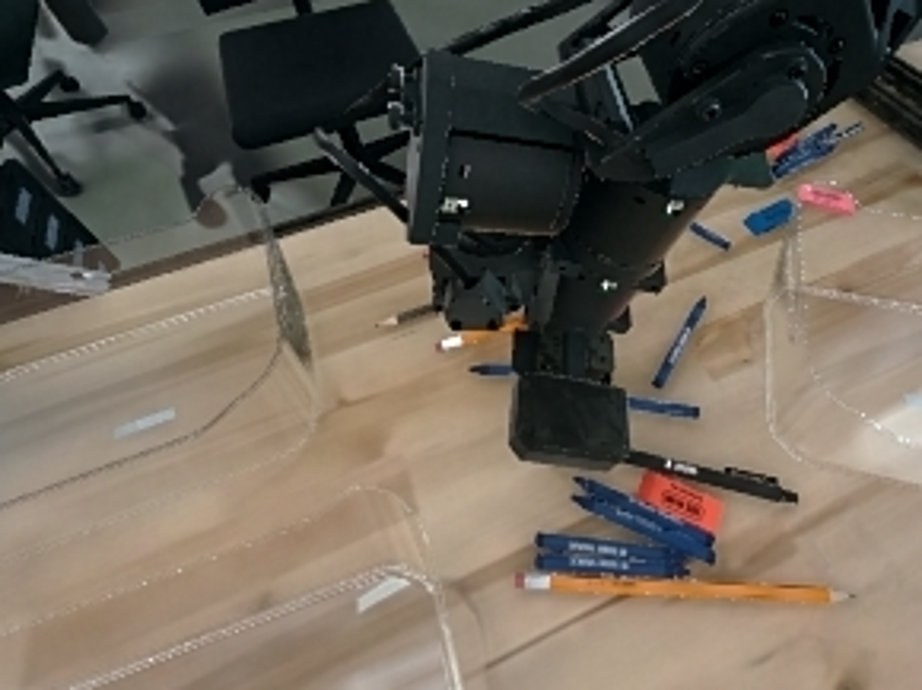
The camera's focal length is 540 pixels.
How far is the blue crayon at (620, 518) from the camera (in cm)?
30.4
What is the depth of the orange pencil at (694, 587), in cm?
29.8
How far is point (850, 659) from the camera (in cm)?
28.7
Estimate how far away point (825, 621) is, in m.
0.298
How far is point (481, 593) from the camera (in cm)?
30.9
